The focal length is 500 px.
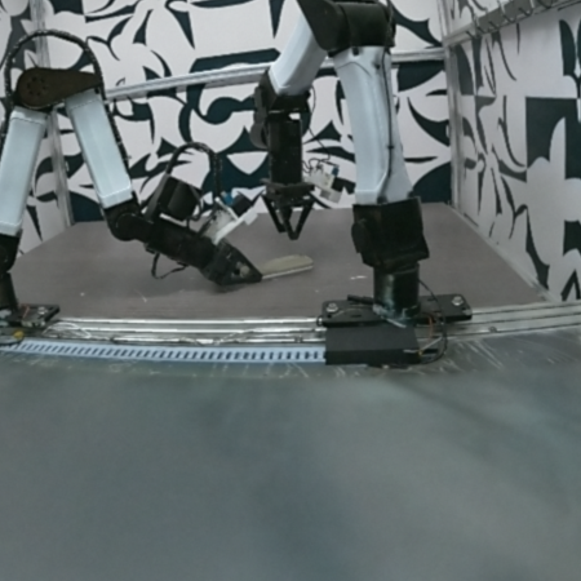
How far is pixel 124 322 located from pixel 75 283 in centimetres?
25.0

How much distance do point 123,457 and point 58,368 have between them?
222 millimetres

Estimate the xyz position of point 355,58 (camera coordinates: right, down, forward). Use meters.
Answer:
(0.089, -0.274, 0.555)

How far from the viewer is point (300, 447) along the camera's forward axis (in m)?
0.453

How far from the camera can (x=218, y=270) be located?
80.1 cm

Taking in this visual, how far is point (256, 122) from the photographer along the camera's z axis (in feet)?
2.904

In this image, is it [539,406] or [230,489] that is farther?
[539,406]

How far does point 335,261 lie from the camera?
0.947m

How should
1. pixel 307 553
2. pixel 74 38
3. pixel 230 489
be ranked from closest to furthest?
pixel 307 553, pixel 230 489, pixel 74 38

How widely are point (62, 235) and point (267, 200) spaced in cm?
72.6

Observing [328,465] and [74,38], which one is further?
[74,38]

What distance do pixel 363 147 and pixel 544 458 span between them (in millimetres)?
411

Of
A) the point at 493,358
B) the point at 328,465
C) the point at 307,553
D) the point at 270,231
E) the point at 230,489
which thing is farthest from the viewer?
the point at 270,231

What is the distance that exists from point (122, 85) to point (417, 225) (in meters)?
1.053

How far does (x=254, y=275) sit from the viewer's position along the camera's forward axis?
2.812ft

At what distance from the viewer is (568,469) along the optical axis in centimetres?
38.1

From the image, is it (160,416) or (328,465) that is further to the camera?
(160,416)

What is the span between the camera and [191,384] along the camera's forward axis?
1.848 feet

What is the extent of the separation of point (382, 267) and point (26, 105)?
53.8 cm

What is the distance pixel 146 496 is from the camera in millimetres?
389

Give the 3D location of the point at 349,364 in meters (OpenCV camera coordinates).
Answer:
(0.071, 0.088, 0.589)

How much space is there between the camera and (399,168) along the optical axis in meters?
0.602

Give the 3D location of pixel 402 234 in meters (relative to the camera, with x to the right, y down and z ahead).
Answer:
(0.142, -0.067, 0.615)
